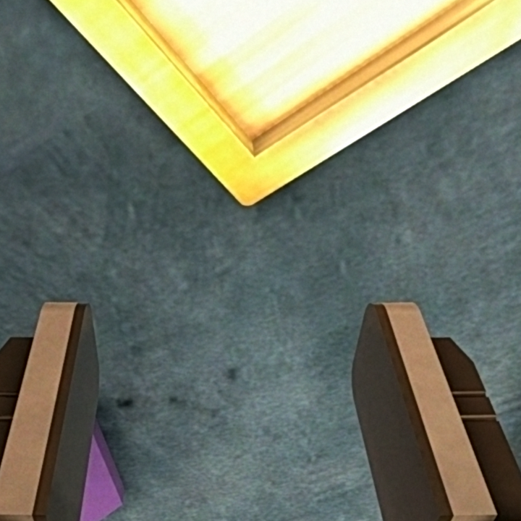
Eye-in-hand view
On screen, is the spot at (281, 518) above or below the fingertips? Below
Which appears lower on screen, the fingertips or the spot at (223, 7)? The fingertips
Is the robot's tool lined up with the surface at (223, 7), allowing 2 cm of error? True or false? False
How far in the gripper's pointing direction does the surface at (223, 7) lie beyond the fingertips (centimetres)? 4.7
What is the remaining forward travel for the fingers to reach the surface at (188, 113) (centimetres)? 4.0
